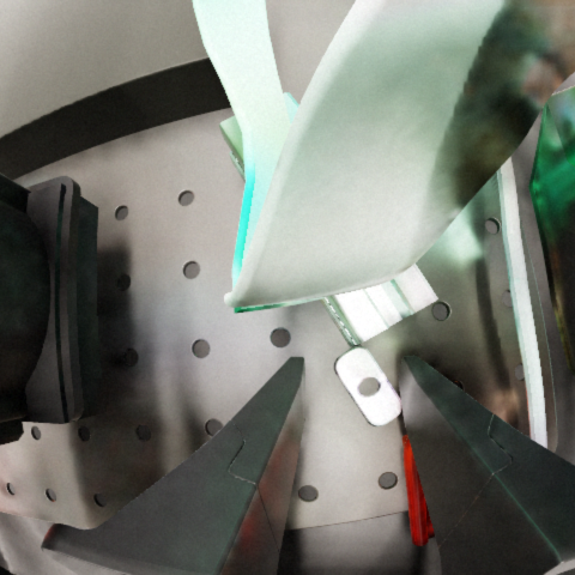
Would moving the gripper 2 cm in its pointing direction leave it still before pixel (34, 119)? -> yes
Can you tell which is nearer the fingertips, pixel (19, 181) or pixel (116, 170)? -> pixel (116, 170)
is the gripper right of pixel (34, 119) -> yes
